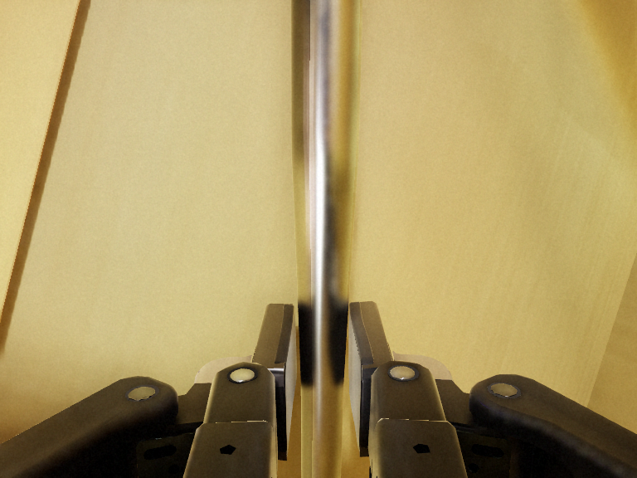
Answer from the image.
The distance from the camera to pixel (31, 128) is 13 centimetres.
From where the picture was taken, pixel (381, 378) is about 12 centimetres away.
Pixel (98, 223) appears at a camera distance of 14 centimetres.
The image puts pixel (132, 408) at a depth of 11 centimetres.
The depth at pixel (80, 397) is 15 centimetres.
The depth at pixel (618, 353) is 31 centimetres.
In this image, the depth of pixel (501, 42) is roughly 21 centimetres.
